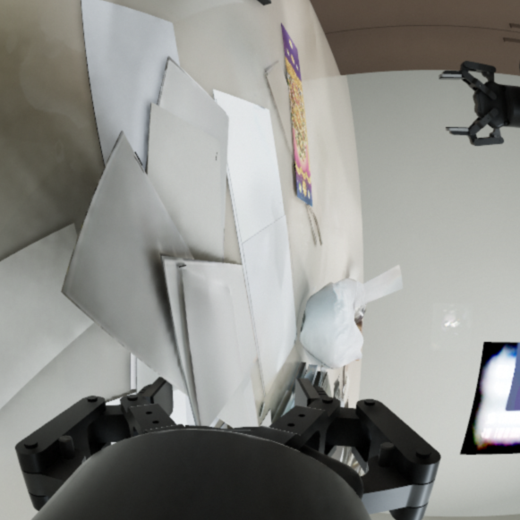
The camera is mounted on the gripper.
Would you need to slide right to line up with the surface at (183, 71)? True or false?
false
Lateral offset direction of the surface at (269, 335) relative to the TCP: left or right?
right
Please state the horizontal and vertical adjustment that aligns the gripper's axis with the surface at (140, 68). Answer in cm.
8.5 centimetres to the left; 25.3 centimetres up
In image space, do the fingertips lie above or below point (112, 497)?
above
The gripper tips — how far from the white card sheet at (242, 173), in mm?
311 millimetres
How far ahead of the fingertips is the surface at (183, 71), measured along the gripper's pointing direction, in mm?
97 millimetres
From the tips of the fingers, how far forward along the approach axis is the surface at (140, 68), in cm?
4.5 centimetres
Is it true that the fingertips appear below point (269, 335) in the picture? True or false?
true
